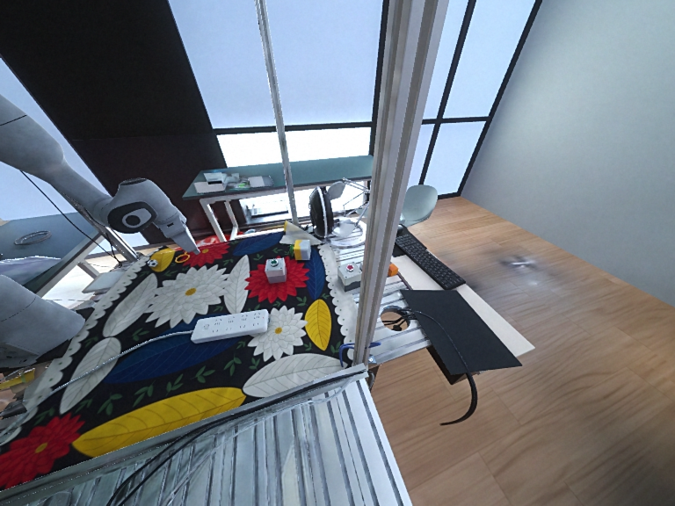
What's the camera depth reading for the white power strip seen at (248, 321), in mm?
Roughly 650 mm
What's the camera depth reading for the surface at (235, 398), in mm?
Roughly 510 mm
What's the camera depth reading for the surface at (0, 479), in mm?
Roughly 400 mm
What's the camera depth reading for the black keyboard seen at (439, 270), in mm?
Roughly 837 mm
